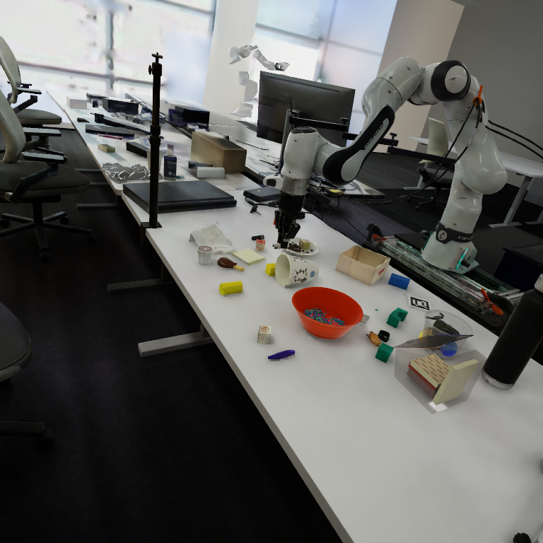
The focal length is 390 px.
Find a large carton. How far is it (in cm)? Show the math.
Pixel: (233, 160)
Opposite edges: (191, 141), (245, 162)
Apparent size = √((245 − 191)² + (162 − 141)²) = 58 px
Physical size ≈ 33.7 cm
Distance = focal length × physical size / apparent size = 390 × 33.7 / 58 = 226.6 cm
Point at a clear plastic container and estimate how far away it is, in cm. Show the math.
Pixel: (452, 379)
Opposite edges: (401, 384), (480, 353)
Apparent size = √((480 − 401)² + (384 − 353)²) = 85 px
Physical size ≈ 17.1 cm
Distance = focal length × physical size / apparent size = 390 × 17.1 / 85 = 78.5 cm
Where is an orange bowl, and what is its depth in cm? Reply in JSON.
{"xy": [307, 295], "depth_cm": 103.0}
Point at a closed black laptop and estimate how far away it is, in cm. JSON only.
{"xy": [170, 201], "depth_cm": 150.1}
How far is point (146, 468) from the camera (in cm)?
134.2
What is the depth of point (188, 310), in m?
2.19
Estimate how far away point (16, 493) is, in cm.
120.0
